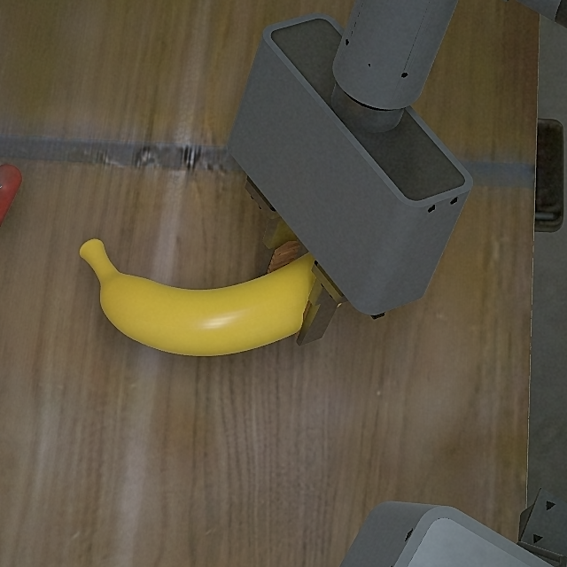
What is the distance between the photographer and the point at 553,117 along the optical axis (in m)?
1.661

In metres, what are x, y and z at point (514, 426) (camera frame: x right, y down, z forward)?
(0.131, 0.081, 1.259)

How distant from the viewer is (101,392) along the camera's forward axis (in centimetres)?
127.4

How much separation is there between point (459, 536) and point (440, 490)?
18.10 inches

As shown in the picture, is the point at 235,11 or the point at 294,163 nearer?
the point at 294,163

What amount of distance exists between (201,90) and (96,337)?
0.199m

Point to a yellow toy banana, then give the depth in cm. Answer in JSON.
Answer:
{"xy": [260, 303], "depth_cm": 120.4}

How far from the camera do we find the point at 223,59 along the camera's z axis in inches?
56.04

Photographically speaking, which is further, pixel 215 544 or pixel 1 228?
pixel 1 228

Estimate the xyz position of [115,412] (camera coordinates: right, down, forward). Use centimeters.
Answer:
(-9.6, 7.4, 126.6)

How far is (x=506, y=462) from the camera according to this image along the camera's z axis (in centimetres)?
124.5

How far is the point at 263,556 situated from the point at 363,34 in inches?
12.18

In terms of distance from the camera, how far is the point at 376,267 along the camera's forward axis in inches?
43.92

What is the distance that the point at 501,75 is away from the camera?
1414mm

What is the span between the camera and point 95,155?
1.378 m

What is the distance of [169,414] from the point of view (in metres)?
1.265

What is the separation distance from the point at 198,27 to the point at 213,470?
1.105 ft

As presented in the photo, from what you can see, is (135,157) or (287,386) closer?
(287,386)
